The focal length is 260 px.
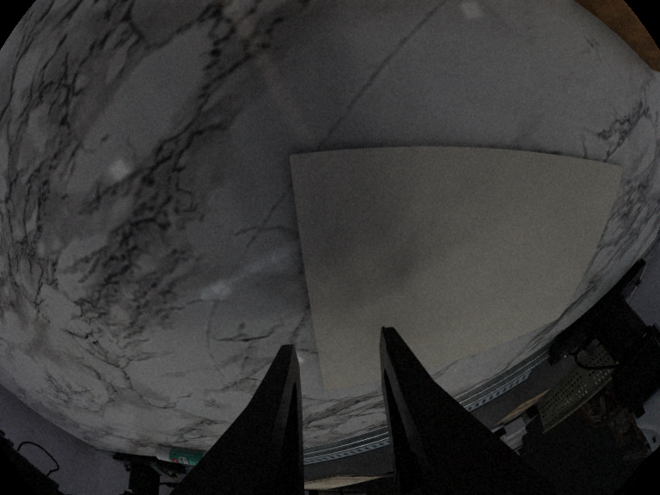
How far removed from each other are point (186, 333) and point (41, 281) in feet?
0.307

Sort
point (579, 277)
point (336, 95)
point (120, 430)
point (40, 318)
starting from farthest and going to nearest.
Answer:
1. point (120, 430)
2. point (579, 277)
3. point (40, 318)
4. point (336, 95)

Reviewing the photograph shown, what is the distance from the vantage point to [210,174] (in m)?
0.074

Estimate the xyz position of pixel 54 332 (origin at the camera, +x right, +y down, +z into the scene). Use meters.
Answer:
(-0.182, 0.056, 0.100)

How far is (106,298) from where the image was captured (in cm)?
9.2

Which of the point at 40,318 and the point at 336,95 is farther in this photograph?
the point at 40,318

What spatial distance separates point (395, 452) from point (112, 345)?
15.5cm

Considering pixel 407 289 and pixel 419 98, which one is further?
pixel 407 289

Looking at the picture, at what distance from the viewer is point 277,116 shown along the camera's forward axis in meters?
0.068

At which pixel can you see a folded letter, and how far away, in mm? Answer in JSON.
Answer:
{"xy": [444, 260], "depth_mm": 104}

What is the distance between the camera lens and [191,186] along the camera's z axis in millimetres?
75

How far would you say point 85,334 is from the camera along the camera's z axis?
0.340 feet

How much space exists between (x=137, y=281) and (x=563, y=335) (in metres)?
0.362

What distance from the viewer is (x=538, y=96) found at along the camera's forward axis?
7.0cm

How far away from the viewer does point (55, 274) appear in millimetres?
80

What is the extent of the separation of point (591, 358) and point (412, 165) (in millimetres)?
685

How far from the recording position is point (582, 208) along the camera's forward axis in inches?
4.02

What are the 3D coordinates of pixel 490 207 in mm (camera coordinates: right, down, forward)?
(65, -16, 93)
